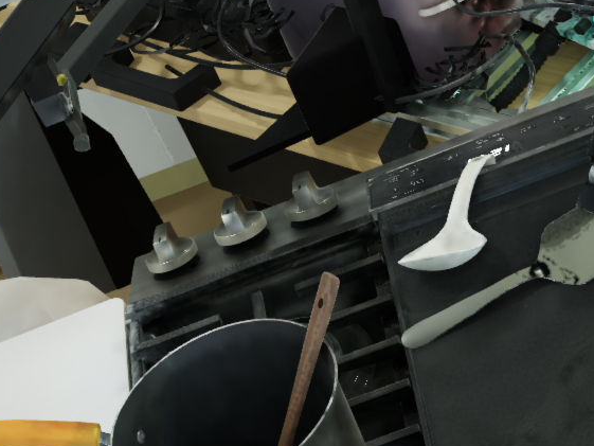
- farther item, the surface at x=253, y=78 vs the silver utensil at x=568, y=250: The surface at x=253, y=78.
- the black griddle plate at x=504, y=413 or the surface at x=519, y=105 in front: The black griddle plate at x=504, y=413.
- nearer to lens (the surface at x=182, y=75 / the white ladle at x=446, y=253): The white ladle at x=446, y=253.
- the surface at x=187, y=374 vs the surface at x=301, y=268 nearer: The surface at x=187, y=374.
